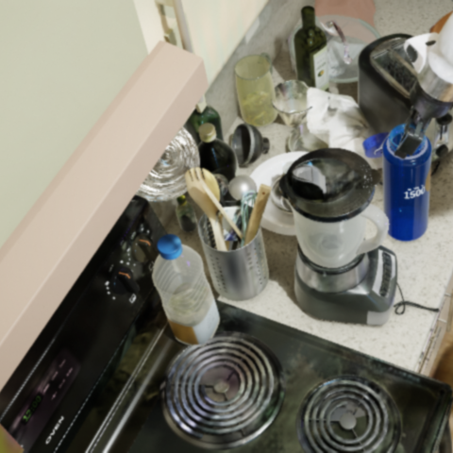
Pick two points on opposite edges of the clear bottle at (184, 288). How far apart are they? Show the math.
Real size ≈ 8.9 cm
Opposite edges: (160, 297), (207, 281)
Size in the image = √((207 − 160)² + (297 − 281)²) = 50 px
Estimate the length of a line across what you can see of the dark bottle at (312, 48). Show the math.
Real size ≈ 7.4 cm
Opposite edges: (294, 50), (327, 48)
Size in the image = √((327 − 294)² + (50 − 48)²) = 33 px
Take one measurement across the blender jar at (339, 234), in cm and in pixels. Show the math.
Real size ≈ 15.8 cm
Opposite edges: (296, 233), (385, 237)
Size in the image = √((385 − 296)² + (237 − 233)²) = 89 px
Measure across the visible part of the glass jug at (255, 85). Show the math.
Real size ≈ 16.8 cm
Opposite edges: (251, 54), (261, 126)
Size in the image = √((261 − 251)² + (126 − 54)²) = 73 px
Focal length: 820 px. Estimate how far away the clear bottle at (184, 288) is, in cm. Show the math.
Distance = focal length × real size / size in the image = 820 × 8.9 / 50 = 146.0 cm
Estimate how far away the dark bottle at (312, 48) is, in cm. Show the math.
Distance = focal length × real size / size in the image = 820 × 7.4 / 33 = 183.9 cm
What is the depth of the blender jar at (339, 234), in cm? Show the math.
Distance = focal length × real size / size in the image = 820 × 15.8 / 89 = 145.6 cm
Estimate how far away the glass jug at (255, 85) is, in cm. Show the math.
Distance = focal length × real size / size in the image = 820 × 16.8 / 73 = 188.7 cm
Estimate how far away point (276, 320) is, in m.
1.634
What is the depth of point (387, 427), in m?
1.416
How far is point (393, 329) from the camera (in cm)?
159.7
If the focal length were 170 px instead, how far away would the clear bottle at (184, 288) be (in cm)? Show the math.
Distance = focal length × real size / size in the image = 170 × 8.9 / 50 = 30.3 cm
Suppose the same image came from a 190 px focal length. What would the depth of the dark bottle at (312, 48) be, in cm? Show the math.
Distance = focal length × real size / size in the image = 190 × 7.4 / 33 = 42.6 cm
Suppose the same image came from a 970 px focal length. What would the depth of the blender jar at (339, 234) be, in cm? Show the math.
Distance = focal length × real size / size in the image = 970 × 15.8 / 89 = 172.2 cm
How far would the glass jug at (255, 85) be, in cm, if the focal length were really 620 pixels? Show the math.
Distance = focal length × real size / size in the image = 620 × 16.8 / 73 = 142.7 cm
